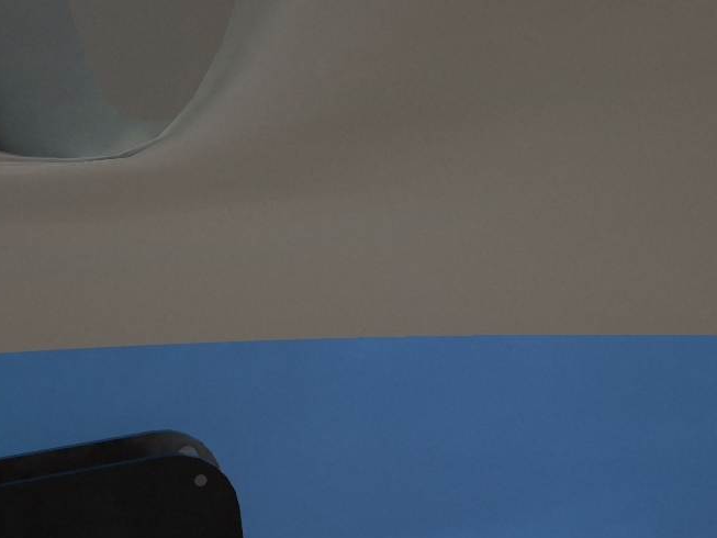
Query: In this picture, how far from the camera is pixel column 29, row 488?
A. 53.3 cm
B. 103.4 cm
Result: B
Query: Taking depth into account, what's the distance between pixel column 36, row 463 and pixel column 170, row 485?
A. 15.8 cm
B. 32.0 cm
Result: A
Query: Estimate the distance between the camera and pixel column 13, row 502.
A. 103.1 cm
B. 205.1 cm
C. 408.3 cm
D. 812.5 cm
Result: A
Query: Please tell me the depth of pixel column 36, row 463 as seen from the camera.
A. 112.8 cm
B. 52.8 cm
Result: A
Query: Tell me the distance from the camera to pixel column 213, row 468.
A. 183.1 cm
B. 108.5 cm
Result: B
